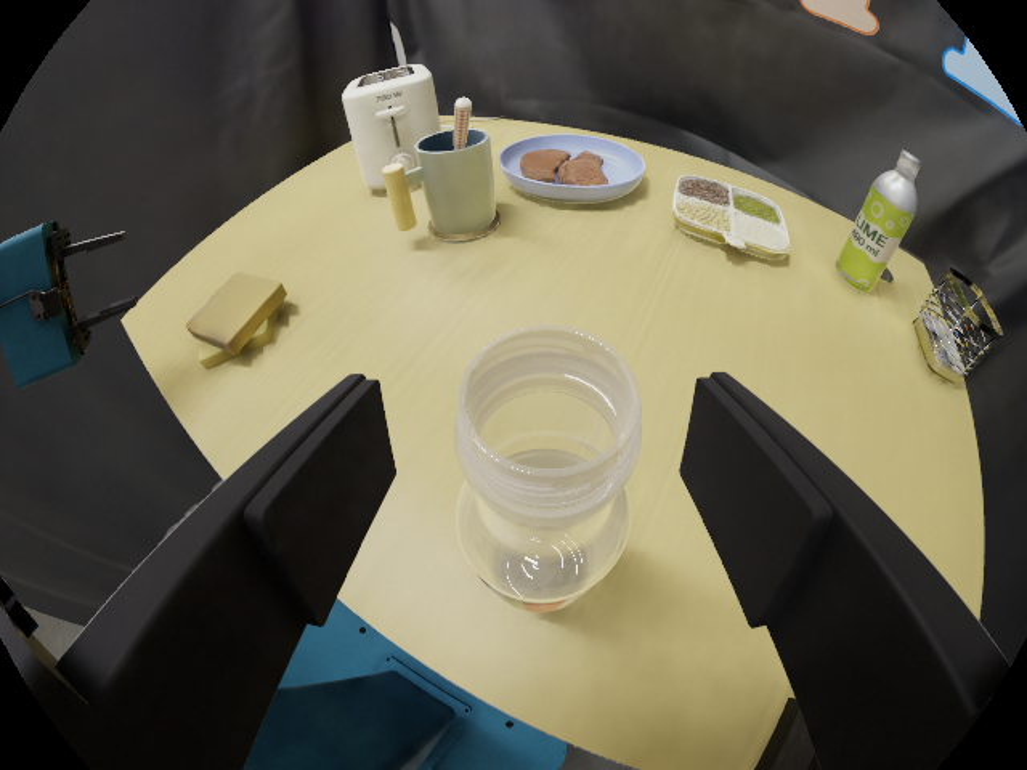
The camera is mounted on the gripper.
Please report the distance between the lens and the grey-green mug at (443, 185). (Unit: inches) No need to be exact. ~15 inches
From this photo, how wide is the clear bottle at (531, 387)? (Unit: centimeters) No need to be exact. ~3 centimeters
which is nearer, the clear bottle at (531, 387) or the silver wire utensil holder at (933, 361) the clear bottle
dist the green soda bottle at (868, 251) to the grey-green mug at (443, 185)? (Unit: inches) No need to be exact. ~20 inches
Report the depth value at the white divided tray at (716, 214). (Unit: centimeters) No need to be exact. ~42 centimeters
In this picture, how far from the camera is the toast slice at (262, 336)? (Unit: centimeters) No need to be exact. ~34 centimeters
